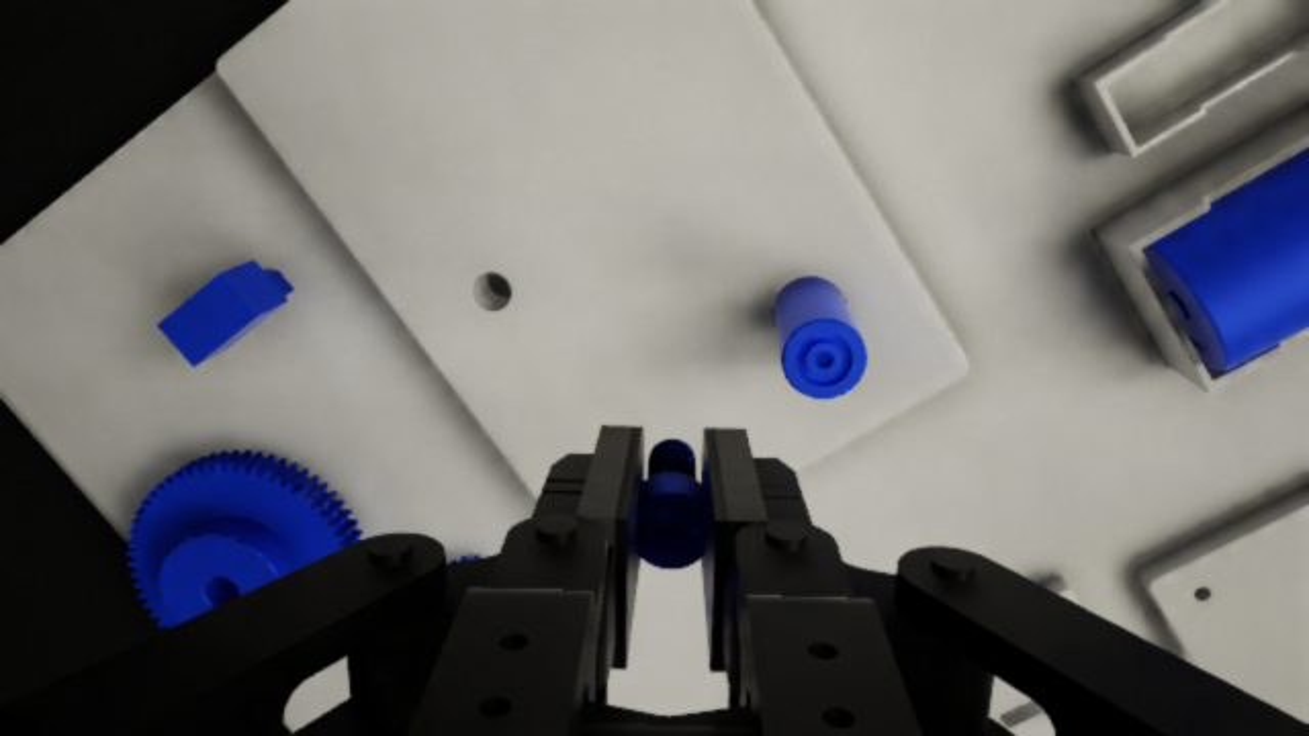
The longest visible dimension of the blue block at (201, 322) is 3.0 centimeters.
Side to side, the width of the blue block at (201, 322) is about 1.3 centimeters.
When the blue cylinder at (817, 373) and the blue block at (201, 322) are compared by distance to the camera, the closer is the blue cylinder.
